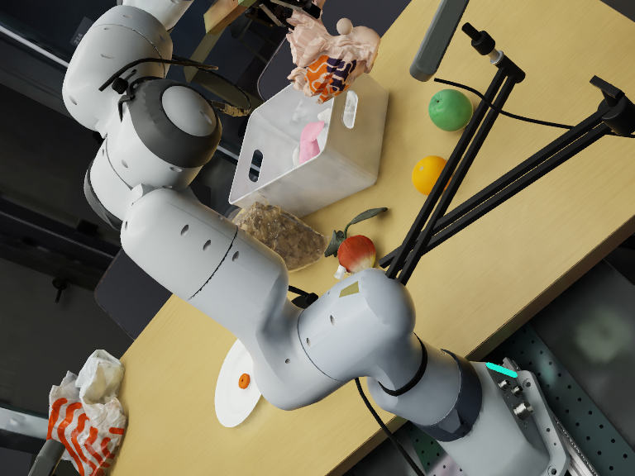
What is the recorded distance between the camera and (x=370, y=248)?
1.237m

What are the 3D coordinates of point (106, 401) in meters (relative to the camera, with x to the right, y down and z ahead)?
(-0.678, 0.524, 2.004)

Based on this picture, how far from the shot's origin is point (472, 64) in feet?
4.153

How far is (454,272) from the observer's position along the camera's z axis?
1.075m

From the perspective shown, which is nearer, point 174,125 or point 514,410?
point 174,125

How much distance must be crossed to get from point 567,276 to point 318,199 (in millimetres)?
676

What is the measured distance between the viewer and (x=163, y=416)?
1729 millimetres

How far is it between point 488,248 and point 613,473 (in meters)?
0.377

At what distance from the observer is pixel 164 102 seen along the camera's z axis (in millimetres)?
683

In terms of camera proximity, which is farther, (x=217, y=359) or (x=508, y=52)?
(x=217, y=359)

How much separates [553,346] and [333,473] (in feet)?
1.467

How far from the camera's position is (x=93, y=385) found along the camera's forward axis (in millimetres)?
1929

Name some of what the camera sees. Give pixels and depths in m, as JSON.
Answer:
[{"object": "red plush toy", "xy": [346, 249], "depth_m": 1.231}, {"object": "pale pink crumpled cloth", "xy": [334, 73], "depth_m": 1.163}, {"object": "green toy apple", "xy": [451, 102], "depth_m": 1.165}]

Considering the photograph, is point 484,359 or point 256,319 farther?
point 484,359

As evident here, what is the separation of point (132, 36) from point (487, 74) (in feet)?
2.355

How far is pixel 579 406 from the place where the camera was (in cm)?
91.0

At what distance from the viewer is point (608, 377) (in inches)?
35.72

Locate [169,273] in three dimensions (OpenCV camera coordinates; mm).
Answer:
(-165, 40, 698)
